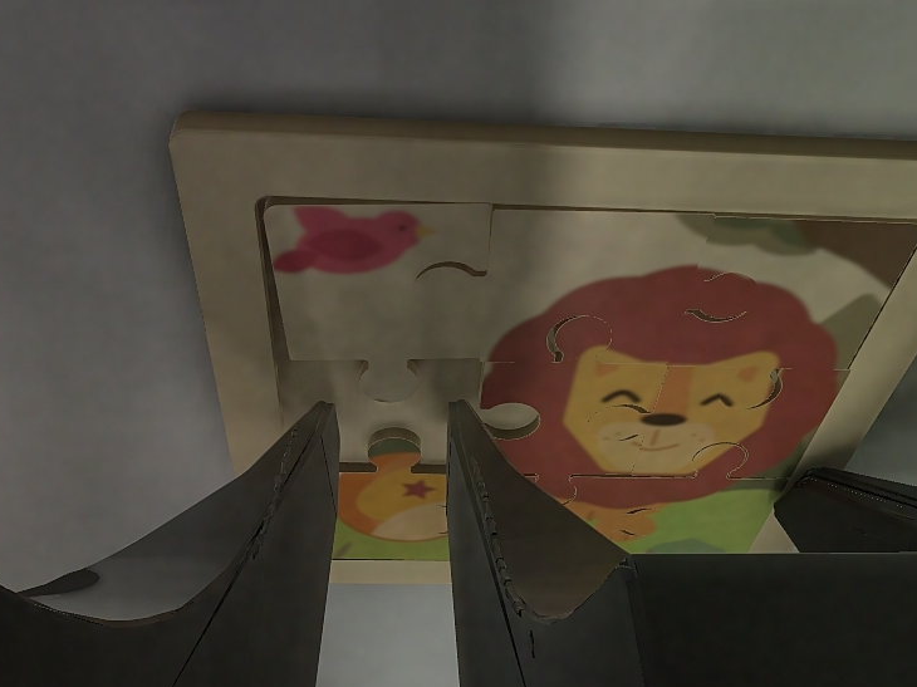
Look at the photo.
- What's the camera's distance to pixel 141,70? Measure in mm.
- The camera is 110 millimetres from pixel 141,70.
- Are my fingertips within 30 millimetres of pixel 682,168?
- No.
- Which way to pixel 447,109 from the tool tip, left or right?
- It's right for pixel 447,109.
- Is pixel 141,70 within 20 millimetres of the gripper's line of approach?
- No.
